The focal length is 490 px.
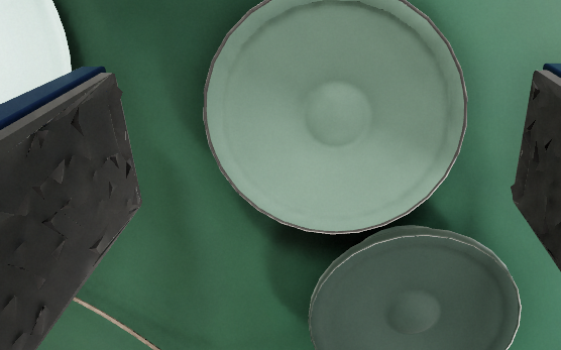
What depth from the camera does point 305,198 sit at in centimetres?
10.5

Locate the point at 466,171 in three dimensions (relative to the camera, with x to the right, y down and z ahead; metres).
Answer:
(0.047, -0.001, 0.118)

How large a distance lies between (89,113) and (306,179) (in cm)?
4.4

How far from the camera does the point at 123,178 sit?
3.51 inches

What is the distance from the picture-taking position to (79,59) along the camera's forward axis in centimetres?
11.7

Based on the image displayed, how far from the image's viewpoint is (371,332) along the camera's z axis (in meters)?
0.121

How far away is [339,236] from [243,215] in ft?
0.085

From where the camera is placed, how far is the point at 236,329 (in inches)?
5.82

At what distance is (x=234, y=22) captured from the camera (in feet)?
0.359

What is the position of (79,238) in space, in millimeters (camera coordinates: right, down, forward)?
(-28, 9, 74)

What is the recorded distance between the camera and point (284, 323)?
0.145 m

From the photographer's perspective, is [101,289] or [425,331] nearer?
[425,331]

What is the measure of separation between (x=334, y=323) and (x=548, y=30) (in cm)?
8.4

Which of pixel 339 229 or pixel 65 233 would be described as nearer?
pixel 65 233

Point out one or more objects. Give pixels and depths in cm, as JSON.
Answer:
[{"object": "grey disc", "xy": [293, 110], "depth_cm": 9.9}]

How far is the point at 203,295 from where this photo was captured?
0.143m

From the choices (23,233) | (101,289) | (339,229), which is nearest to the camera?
(23,233)

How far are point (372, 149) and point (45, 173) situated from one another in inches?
2.34
